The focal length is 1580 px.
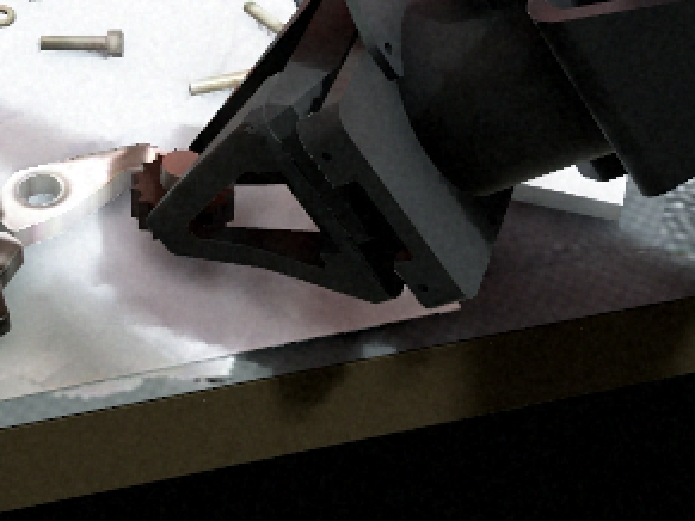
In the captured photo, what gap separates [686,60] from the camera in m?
0.35

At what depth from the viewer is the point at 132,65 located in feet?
1.82

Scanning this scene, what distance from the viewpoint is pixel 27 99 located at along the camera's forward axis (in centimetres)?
53.9

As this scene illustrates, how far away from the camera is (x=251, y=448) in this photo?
1.571 ft

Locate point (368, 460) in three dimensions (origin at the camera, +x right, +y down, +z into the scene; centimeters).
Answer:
(1.6, 15.2, 119.5)

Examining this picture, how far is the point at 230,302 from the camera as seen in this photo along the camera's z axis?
1.562ft

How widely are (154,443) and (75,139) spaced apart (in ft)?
0.39

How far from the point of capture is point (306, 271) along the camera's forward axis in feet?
1.45

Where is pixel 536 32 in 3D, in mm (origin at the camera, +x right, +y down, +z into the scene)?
(45, -54, 380)

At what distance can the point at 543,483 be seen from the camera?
3.905 feet

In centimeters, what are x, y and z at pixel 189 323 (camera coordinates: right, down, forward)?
(-4.7, 1.9, 46.9)

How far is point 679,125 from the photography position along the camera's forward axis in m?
0.37

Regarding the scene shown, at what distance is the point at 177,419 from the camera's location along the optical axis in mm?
459
